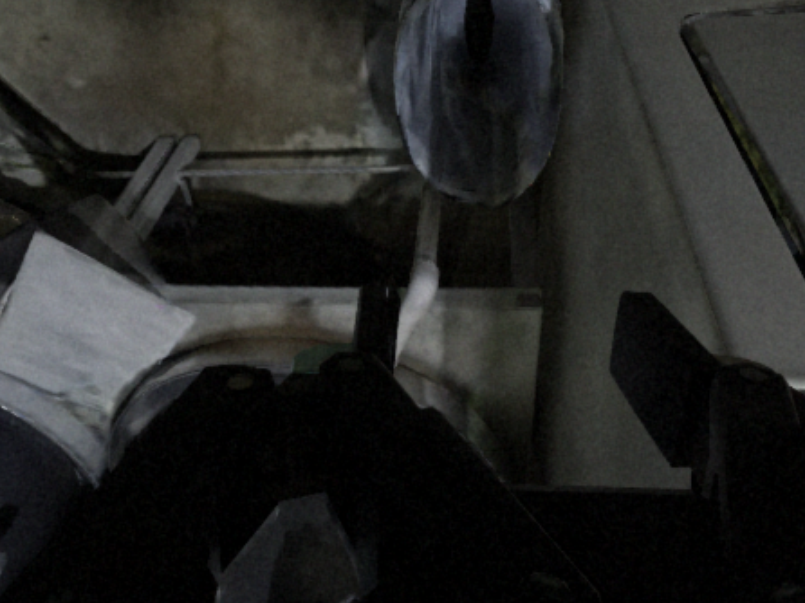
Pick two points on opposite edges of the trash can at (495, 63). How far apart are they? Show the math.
True size ≈ 18.8 cm
Endpoints: (393, 63), (564, 63)
Apparent size = 564 − 393 = 171 px
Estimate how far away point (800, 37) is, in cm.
54.4
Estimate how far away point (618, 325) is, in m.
0.17
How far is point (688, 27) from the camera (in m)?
0.58
